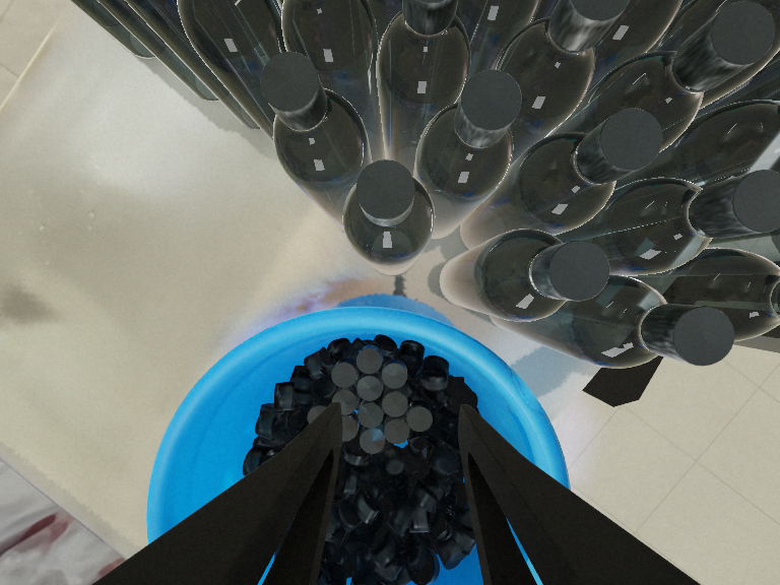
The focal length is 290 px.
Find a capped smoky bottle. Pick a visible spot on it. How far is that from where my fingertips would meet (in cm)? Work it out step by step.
Where the fingertips would meet: pixel (400, 417), depth ≈ 10.4 cm
Capped smoky bottle: pixel (483, 288), depth ≈ 18.5 cm
Forward = object depth - fingertip depth = 18.5 - 10.4 = 8.1 cm
Right of the fingertips ≈ 5.6 cm
Down from the fingertips ≈ -4.7 cm
Straight-line distance = sqrt(forward^2 + right^2 + down^2) = sqrt(8.1^2 + 5.6^2 + (-4.7)^2) = 10.9 cm
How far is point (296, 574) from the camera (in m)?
0.072
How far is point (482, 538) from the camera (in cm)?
7.7
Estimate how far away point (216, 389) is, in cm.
22.8
